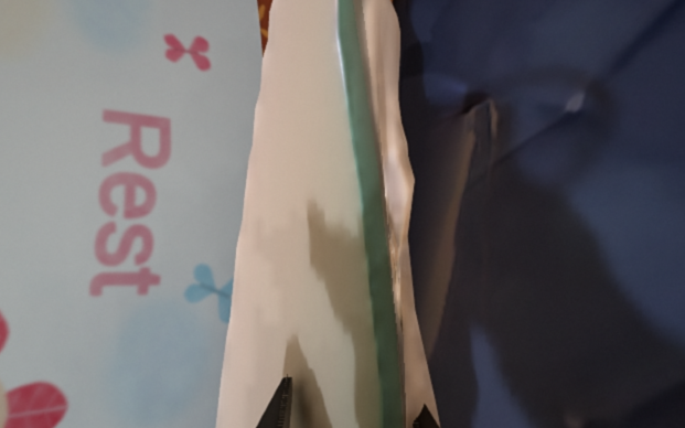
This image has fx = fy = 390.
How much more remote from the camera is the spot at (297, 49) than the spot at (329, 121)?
48 mm

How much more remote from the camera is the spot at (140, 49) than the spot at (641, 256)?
66 mm

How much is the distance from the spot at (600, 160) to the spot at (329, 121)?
300 mm

